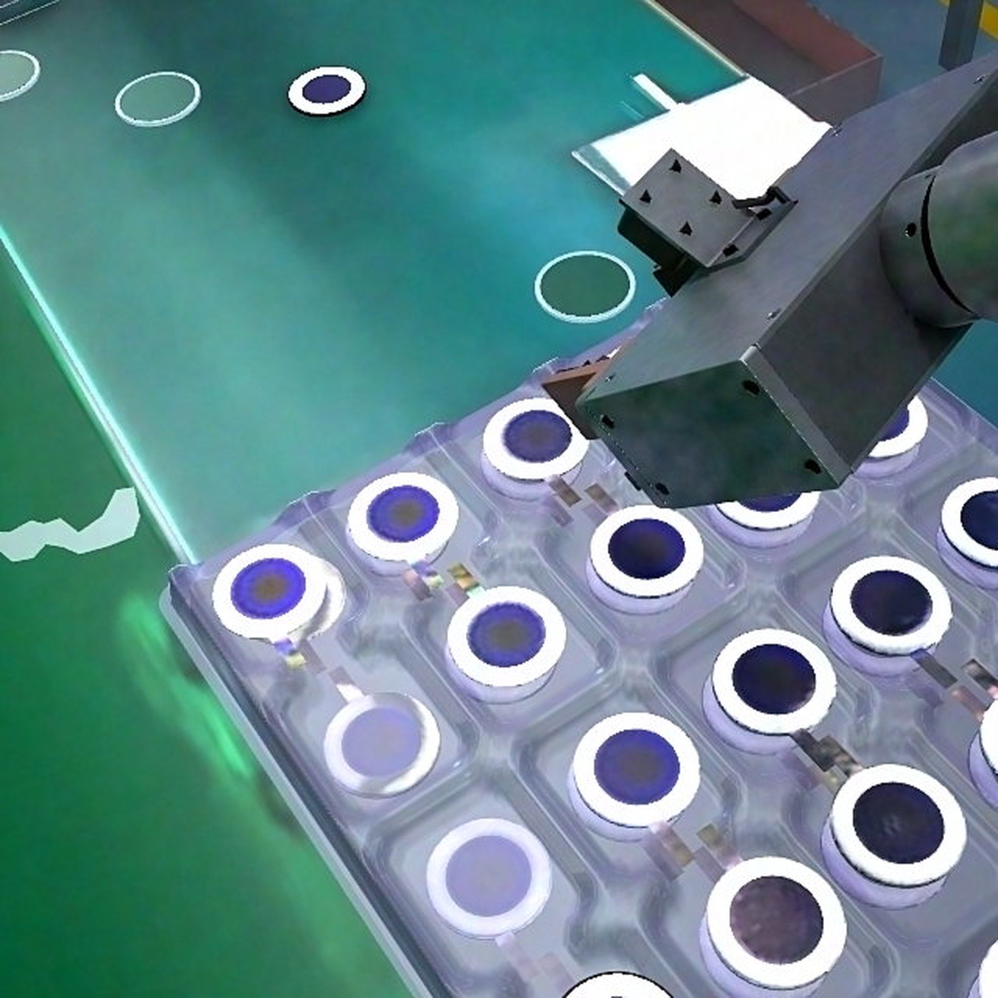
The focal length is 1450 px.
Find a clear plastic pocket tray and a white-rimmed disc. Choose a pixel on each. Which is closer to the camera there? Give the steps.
Clear plastic pocket tray: at (471, 839), depth: about 47.5 cm
White-rimmed disc: at (490, 622), depth: about 52.5 cm
Compare the depths: 47.5 < 52.5
Answer: clear plastic pocket tray
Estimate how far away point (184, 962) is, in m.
0.488
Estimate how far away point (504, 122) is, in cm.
76.4
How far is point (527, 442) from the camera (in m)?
0.578
